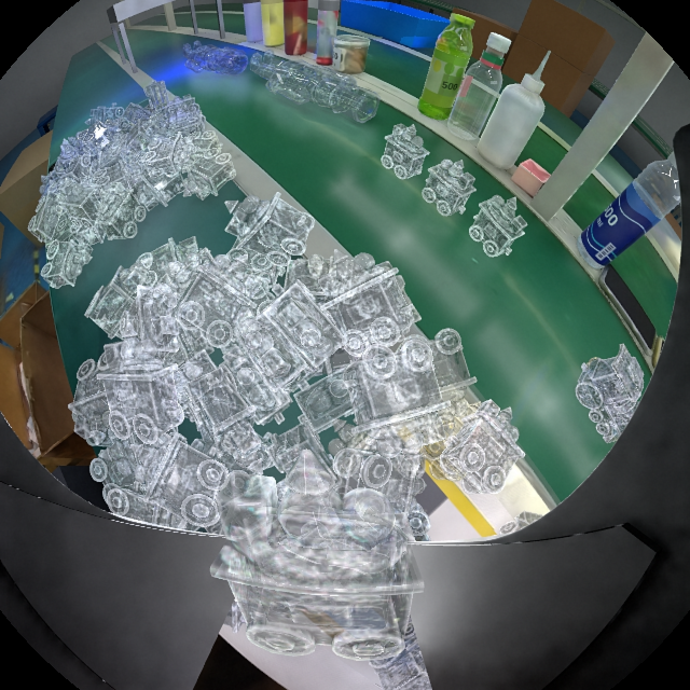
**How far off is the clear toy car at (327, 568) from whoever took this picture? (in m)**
0.058 m.

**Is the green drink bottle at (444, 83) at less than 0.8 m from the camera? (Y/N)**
Y.

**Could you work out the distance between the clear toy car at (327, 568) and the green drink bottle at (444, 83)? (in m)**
0.595 m.

